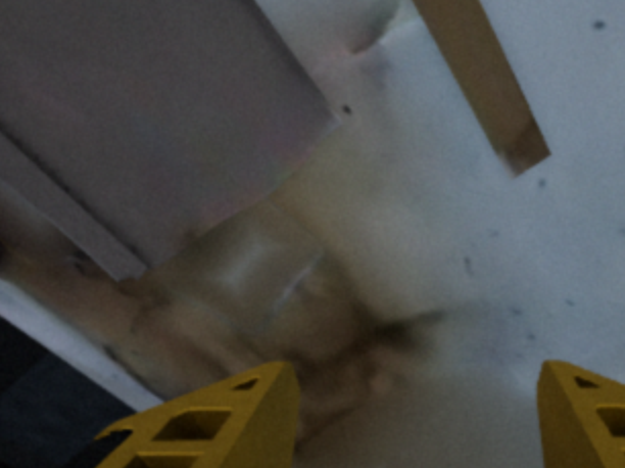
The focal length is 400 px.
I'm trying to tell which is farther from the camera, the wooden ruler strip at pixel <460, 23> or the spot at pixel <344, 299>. The spot at pixel <344, 299> is further away.
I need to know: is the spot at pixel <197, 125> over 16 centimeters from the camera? Yes.
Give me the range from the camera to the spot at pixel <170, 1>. Close to 20.5 centimeters.
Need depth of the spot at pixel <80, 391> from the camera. 148.0 centimeters or so.
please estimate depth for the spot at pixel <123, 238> Roughly 25.6 centimeters from the viewpoint.
